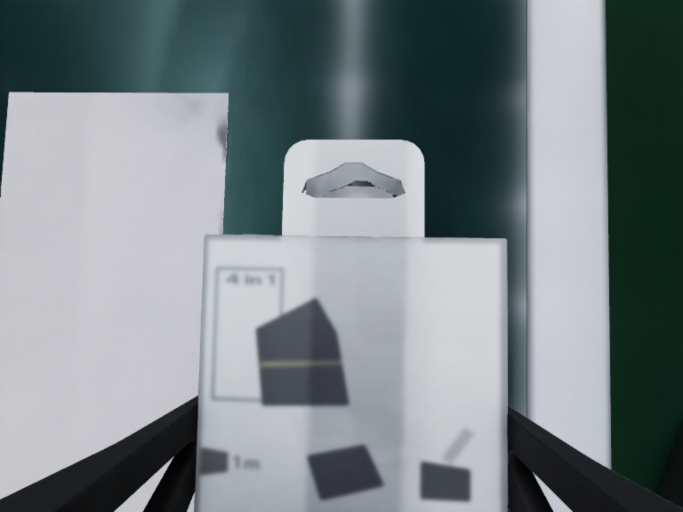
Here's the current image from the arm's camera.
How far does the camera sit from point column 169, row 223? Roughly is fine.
0.15 m.
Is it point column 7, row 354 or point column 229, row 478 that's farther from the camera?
I think point column 7, row 354.
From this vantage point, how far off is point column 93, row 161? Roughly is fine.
Maybe 0.16 m.
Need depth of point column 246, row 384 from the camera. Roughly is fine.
0.09 m.
